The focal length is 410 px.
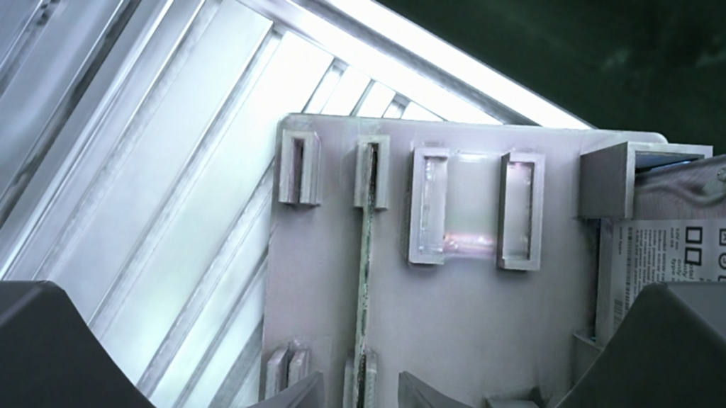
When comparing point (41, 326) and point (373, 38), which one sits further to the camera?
point (373, 38)

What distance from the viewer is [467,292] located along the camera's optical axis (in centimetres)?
21.5

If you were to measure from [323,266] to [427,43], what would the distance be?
5.34 inches

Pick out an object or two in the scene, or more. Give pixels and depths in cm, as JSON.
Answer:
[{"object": "ram stick", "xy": [359, 357], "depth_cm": 18.9}]

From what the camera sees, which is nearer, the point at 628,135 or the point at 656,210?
the point at 656,210

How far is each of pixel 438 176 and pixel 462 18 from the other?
101.0 centimetres

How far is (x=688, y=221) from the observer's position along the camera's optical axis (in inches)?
5.48

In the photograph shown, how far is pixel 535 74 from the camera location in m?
1.062

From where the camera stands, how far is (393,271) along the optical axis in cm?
21.5

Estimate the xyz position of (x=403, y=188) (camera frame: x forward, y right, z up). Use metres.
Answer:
(0.217, 0.021, 0.009)

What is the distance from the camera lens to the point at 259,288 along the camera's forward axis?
223mm

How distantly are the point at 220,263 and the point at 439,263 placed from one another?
126mm

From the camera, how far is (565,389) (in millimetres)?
212

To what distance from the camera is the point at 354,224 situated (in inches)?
8.52

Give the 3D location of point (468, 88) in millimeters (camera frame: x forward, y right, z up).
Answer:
(229, 59, 65)

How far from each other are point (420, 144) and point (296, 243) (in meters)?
0.085

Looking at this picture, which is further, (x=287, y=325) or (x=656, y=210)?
(x=287, y=325)

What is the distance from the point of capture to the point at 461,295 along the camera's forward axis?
0.215 metres
